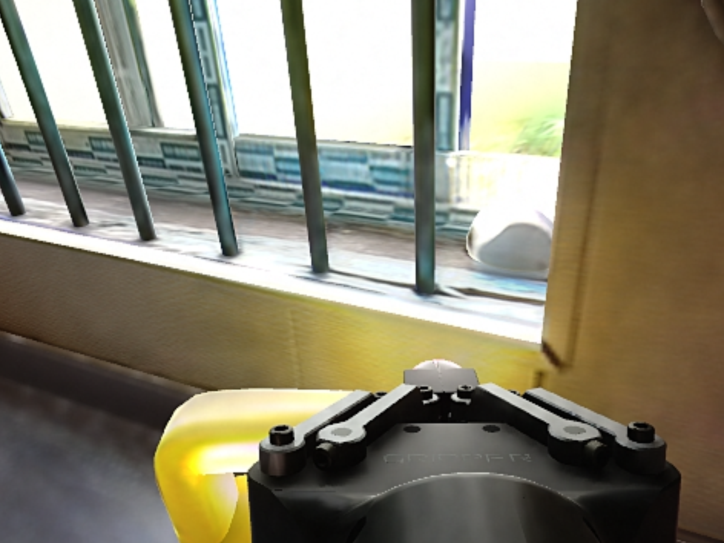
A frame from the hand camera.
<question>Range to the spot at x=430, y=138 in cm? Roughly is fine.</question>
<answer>35 centimetres</answer>
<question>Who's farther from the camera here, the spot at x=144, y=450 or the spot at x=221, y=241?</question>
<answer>the spot at x=144, y=450</answer>
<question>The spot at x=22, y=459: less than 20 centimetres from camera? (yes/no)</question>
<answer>no</answer>
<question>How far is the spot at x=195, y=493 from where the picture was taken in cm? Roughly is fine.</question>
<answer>24 centimetres</answer>
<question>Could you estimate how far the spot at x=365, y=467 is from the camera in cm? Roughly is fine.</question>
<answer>12 centimetres</answer>
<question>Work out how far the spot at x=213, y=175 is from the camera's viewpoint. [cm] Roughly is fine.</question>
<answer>44 centimetres</answer>
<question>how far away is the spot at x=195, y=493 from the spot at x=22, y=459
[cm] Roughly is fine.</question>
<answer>40 centimetres</answer>
